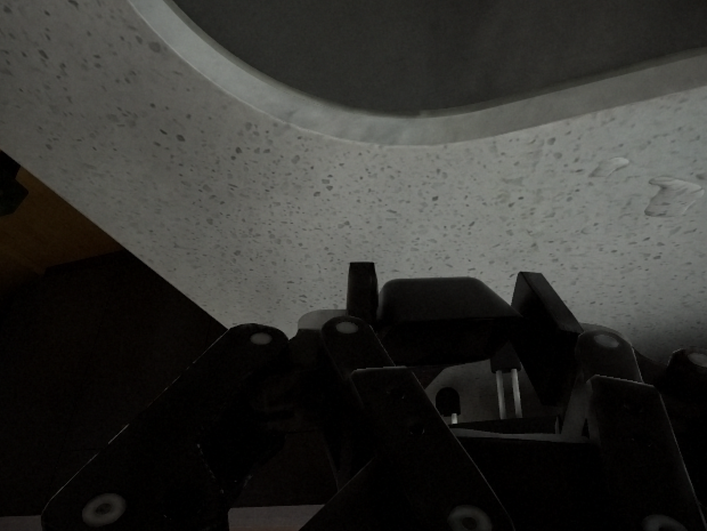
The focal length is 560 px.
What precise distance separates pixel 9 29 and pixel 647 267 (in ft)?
0.993

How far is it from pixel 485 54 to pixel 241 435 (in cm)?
20.2

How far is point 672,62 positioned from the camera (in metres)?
0.211

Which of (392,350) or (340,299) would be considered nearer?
(392,350)

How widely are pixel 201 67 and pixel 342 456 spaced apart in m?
0.154

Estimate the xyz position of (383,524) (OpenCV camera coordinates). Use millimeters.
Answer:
(4, 36, 79)

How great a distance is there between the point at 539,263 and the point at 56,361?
1.720 metres

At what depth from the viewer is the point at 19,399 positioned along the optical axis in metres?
1.652

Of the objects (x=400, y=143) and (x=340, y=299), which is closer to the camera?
(x=400, y=143)

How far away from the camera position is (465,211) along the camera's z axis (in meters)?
0.264

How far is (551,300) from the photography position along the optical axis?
0.484 ft

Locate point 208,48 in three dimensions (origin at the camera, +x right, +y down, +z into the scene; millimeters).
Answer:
(-54, -81, 211)

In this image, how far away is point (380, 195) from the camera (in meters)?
0.256

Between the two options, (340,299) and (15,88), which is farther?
(340,299)

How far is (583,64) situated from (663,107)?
0.037 m

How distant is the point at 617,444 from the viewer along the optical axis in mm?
87

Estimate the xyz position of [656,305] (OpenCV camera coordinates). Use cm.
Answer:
(17.8, 2.4, 33.0)

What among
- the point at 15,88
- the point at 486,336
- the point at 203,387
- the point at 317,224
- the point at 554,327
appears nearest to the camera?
the point at 203,387

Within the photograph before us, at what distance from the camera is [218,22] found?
0.222 meters

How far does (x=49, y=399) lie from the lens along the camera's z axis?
1.606 metres

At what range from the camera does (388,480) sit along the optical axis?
0.083 m

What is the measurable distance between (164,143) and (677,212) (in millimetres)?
229

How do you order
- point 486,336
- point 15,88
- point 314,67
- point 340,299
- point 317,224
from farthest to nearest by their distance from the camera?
point 340,299 > point 317,224 > point 314,67 > point 15,88 > point 486,336
